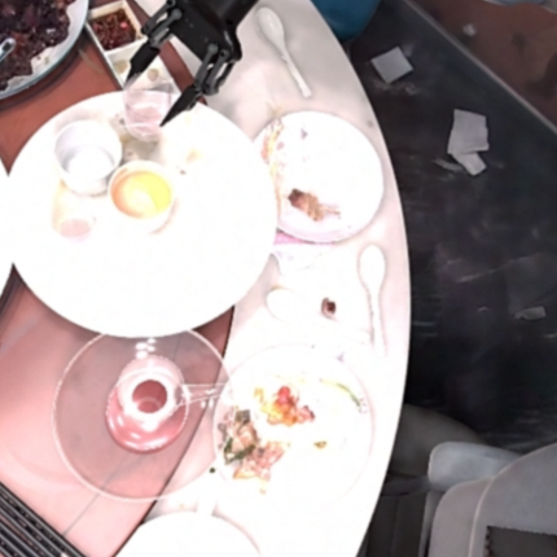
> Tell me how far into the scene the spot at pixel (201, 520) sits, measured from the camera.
0.90 metres
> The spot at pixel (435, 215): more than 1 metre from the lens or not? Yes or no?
Yes
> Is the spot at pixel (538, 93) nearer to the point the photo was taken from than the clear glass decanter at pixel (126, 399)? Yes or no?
No
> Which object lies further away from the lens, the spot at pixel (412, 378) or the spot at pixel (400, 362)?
The spot at pixel (412, 378)
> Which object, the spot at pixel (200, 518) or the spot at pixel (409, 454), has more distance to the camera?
The spot at pixel (409, 454)
